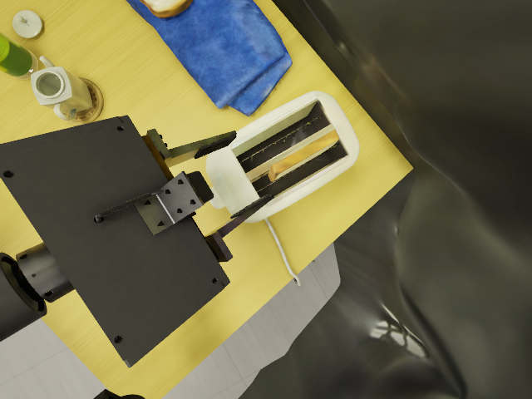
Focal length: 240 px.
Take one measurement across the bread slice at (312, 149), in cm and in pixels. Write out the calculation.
Actual size ≈ 12.2 cm
Opposite edges: (267, 175), (338, 135)
Size in pixels = √((338 − 267)² + (175 − 135)²) = 81 px
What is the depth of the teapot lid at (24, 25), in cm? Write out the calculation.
Actual size ≈ 5.6 cm
Opposite edges: (17, 33), (37, 14)
Size in pixels = √((37 − 17)² + (33 − 14)²) = 28 px
Depth = focal length × actual size / size in pixels = 240 × 5.6 / 28 = 48.0 cm
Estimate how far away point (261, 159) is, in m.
0.417
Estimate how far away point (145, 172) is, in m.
0.180
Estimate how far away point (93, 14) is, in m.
0.494
